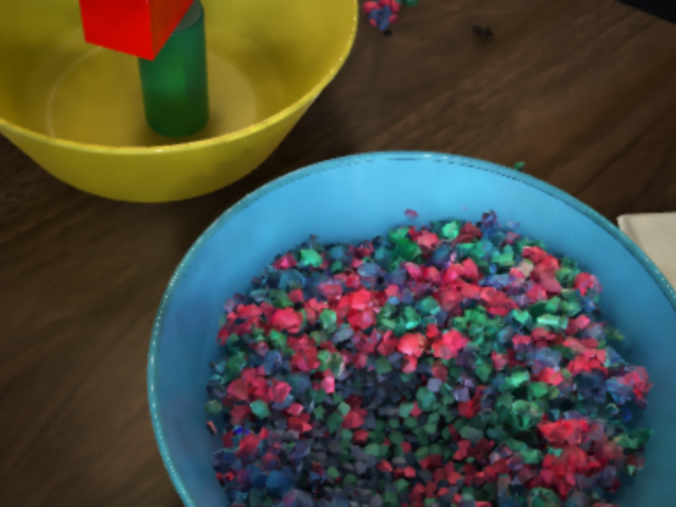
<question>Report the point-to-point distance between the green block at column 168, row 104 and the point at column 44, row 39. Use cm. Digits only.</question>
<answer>8.2</answer>
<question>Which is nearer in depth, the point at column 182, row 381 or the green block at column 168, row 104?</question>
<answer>point at column 182, row 381</answer>
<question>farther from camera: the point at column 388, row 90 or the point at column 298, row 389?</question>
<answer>point at column 388, row 90</answer>
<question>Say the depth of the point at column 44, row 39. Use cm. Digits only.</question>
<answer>44.1</answer>
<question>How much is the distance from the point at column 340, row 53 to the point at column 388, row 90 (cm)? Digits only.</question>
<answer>8.8</answer>
